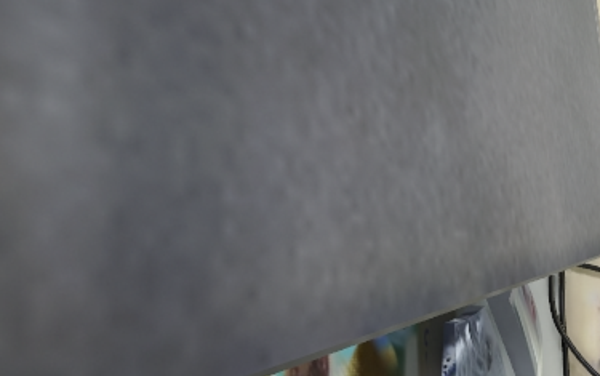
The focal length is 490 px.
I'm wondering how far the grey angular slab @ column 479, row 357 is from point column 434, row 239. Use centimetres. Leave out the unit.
23.4
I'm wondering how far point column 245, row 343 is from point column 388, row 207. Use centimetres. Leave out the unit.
5.3
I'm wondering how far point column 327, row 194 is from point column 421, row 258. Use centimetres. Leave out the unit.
3.8
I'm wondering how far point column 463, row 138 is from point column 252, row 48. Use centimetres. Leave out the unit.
8.5
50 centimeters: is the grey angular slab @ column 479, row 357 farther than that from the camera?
No.
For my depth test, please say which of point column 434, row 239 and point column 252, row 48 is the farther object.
point column 434, row 239
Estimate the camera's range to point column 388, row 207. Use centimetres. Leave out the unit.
11.8
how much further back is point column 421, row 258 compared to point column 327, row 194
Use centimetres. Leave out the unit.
2.4
